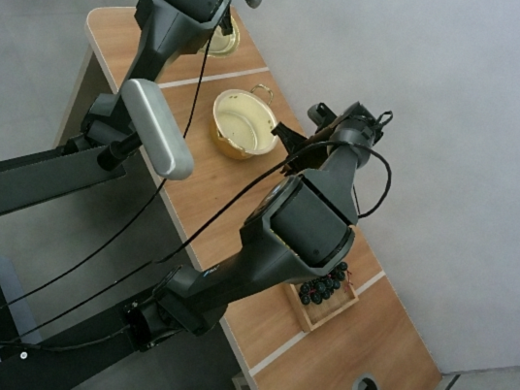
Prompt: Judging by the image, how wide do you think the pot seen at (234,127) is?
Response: 0.160 meters

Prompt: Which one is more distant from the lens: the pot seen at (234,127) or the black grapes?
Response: the pot

